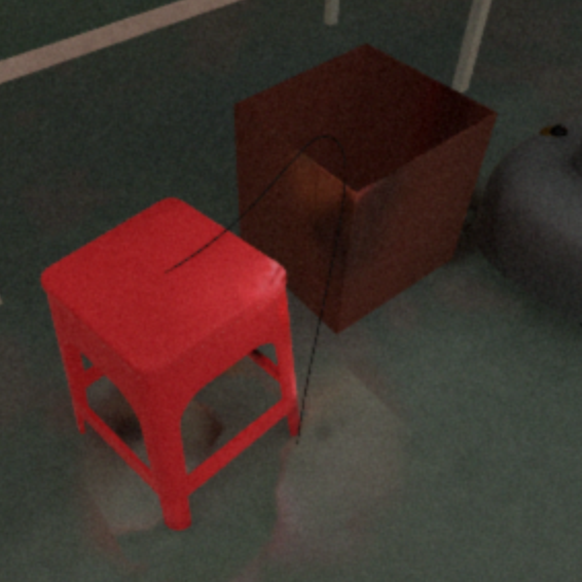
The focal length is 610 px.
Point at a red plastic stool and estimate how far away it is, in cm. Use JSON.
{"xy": [89, 295], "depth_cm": 97.3}
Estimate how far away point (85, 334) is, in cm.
97.5
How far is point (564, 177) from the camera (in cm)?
136.3
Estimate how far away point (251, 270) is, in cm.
98.3
